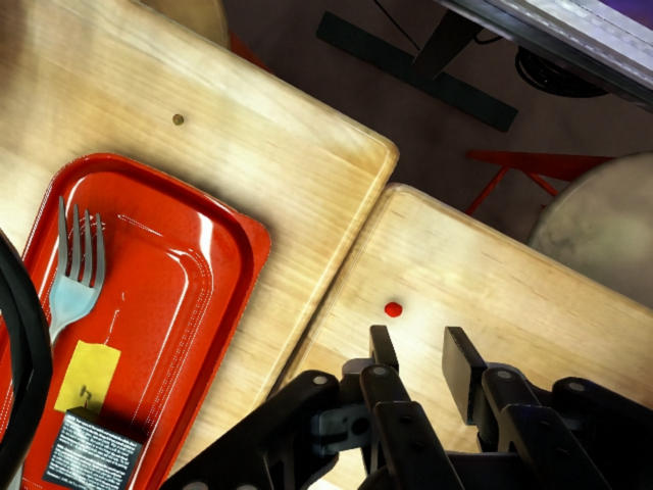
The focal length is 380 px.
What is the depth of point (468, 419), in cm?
12.9
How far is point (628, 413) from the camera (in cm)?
9.8
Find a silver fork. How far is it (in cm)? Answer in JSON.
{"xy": [65, 298], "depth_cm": 20.0}
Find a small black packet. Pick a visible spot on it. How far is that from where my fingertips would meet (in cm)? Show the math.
Where the fingertips would meet: pixel (413, 347), depth ≈ 16.4 cm
Small black packet: pixel (85, 453), depth ≈ 20.4 cm
Ahead = object depth - fingertip depth = 20.4 - 16.4 = 4.0 cm
Right of the fingertips ≈ -16.6 cm
Down from the fingertips ≈ 6.8 cm
Distance = √(ahead² + right² + down²) = √(4.0² + (-16.6)² + 6.8²) = 18.4 cm
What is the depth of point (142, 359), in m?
0.207
